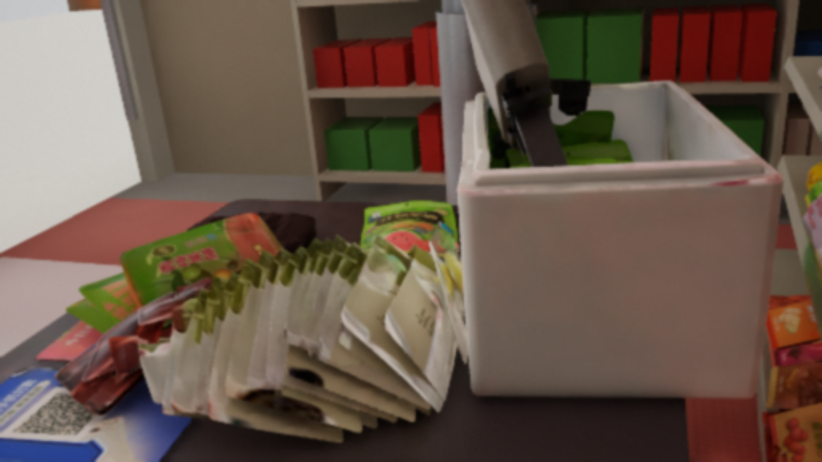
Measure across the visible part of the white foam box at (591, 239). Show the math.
True size: about 20.8 cm
Edge pixels: (461, 239), (776, 239)
Apparent size = 776 - 461 = 315 px
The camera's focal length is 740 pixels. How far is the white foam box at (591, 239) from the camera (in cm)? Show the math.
Distance from the camera = focal length * true size / apparent size = 740 * 20.8 / 315 = 48.9 cm
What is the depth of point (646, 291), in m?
0.513
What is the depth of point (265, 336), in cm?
55.5
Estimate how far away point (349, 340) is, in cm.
54.8
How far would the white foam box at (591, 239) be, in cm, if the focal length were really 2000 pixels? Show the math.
Distance from the camera = focal length * true size / apparent size = 2000 * 20.8 / 315 = 132.1 cm
